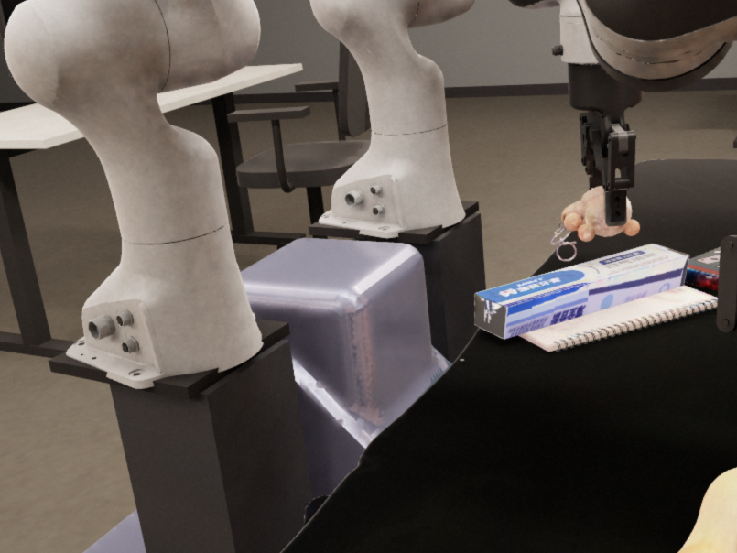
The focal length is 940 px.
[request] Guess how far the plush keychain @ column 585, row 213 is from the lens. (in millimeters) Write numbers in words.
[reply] One thousand six millimetres
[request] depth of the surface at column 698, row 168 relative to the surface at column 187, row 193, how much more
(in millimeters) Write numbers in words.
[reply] Six hundred twenty-one millimetres
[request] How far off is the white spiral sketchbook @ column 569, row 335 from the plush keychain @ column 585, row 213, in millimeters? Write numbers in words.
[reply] One hundred forty-four millimetres
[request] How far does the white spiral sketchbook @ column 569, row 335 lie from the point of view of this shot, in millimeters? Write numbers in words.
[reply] Nine hundred forty-four millimetres
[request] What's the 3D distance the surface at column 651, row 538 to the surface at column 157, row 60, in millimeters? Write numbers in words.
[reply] Five hundred eighty-eight millimetres
